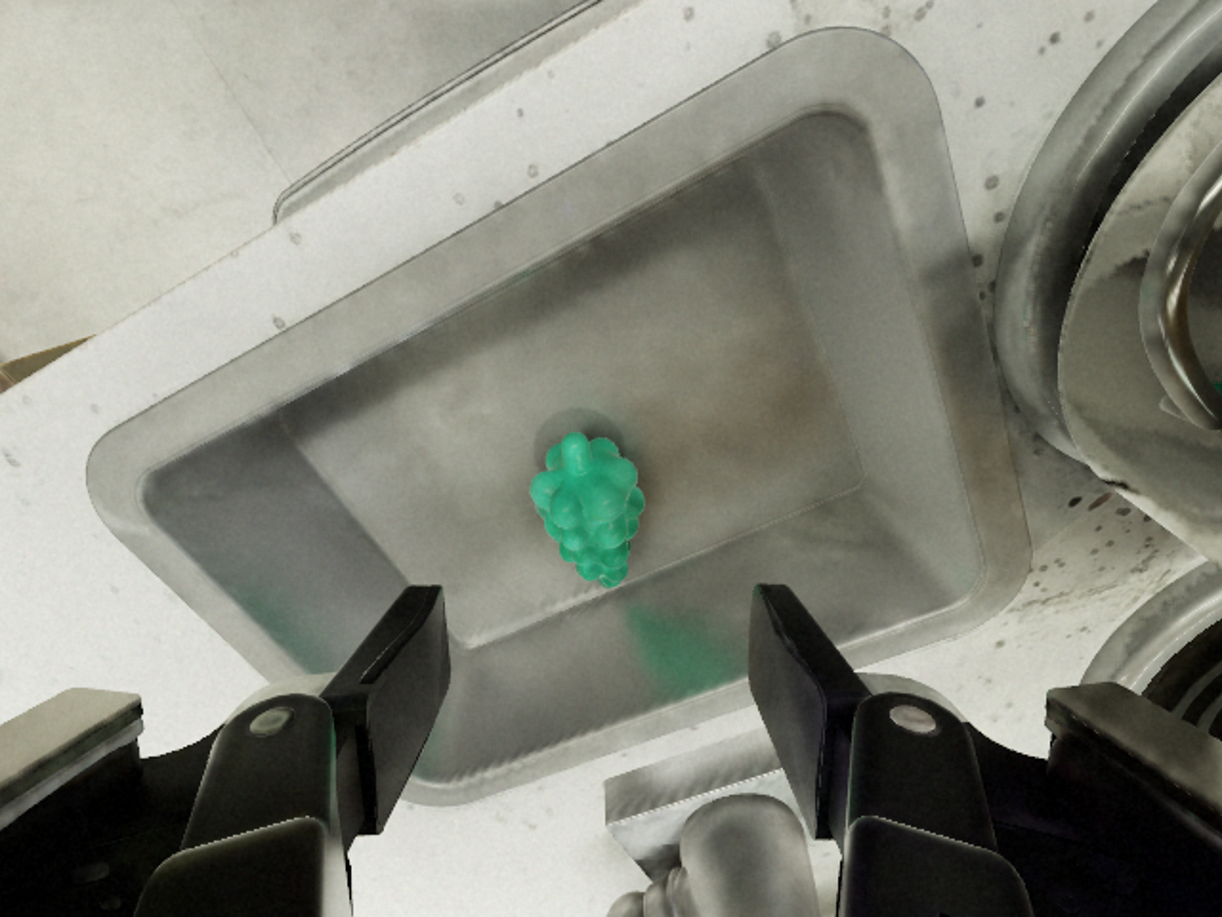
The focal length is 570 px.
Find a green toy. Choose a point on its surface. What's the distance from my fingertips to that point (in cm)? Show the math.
Where the fingertips would meet: at (600, 617), depth: about 11.6 cm
Green toy: at (594, 501), depth: about 20.4 cm
Forward = object depth - fingertip depth = 20.4 - 11.6 = 8.8 cm
Right of the fingertips: about -0.3 cm
Down from the fingertips: about -1.7 cm
Straight-line distance = sqrt(forward^2 + right^2 + down^2) = sqrt(8.8^2 + (-0.3)^2 + (-1.7)^2) = 9.0 cm
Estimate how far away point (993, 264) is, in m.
0.145
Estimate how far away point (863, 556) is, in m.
0.222
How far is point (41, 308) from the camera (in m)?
0.702
